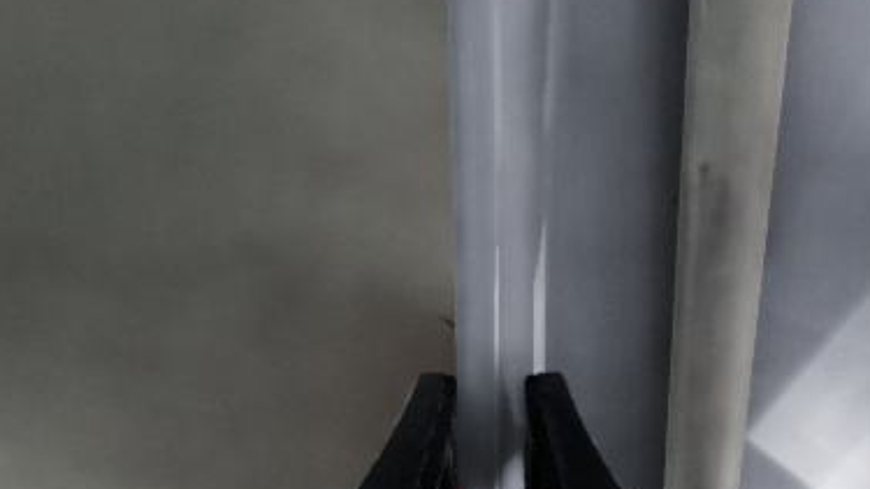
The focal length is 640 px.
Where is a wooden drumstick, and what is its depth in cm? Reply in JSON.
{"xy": [752, 73], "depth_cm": 9.5}
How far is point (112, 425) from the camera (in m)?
0.237
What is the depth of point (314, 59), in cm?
20.3
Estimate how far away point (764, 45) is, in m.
0.093
